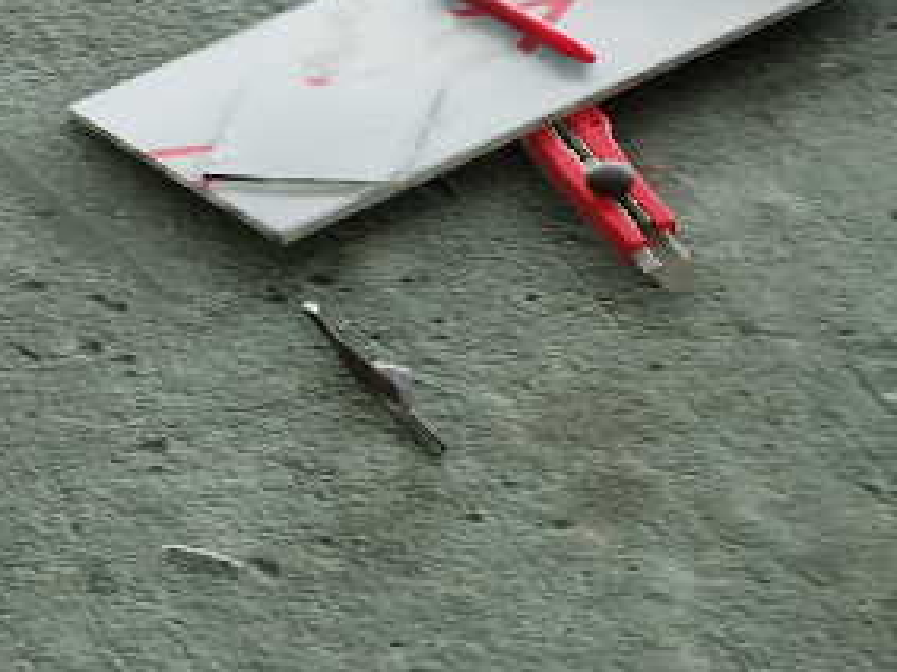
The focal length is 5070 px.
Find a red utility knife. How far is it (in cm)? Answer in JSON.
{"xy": [638, 239], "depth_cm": 219.7}
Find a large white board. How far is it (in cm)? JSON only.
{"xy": [660, 33], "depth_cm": 232.7}
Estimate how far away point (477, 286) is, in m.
2.202
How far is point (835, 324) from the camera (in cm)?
215.3
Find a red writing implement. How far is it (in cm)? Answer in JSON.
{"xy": [477, 1], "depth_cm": 236.6}
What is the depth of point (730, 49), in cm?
234.3
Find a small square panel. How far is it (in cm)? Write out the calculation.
Location: (356, 128)
Endpoints: (225, 127), (424, 133)
Size in the image = √((424 - 225)² + (133 - 127)²) = 199 px
True size ≈ 9.2 cm
Distance from the camera = focal length · true size / size in the image = 5070 · 9.2 / 199 = 234.4 cm
